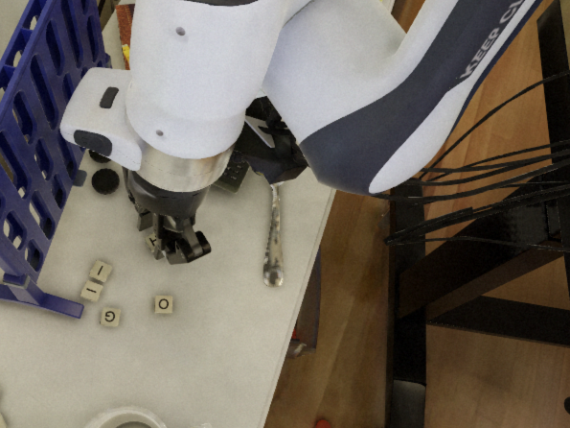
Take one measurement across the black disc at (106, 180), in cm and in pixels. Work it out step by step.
Real size ≈ 3.2 cm
Edge pixels: (92, 187), (117, 175)
Size in the image = √((117 - 92)² + (187 - 175)²) = 28 px
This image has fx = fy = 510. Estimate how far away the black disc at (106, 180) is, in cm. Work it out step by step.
Depth = focal length × real size / size in the image = 510 × 3.2 / 28 = 58.3 cm
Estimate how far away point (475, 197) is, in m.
1.375
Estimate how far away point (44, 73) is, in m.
0.411
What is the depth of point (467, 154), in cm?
142.0
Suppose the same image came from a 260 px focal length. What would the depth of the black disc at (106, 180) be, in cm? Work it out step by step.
Depth = focal length × real size / size in the image = 260 × 3.2 / 28 = 29.7 cm
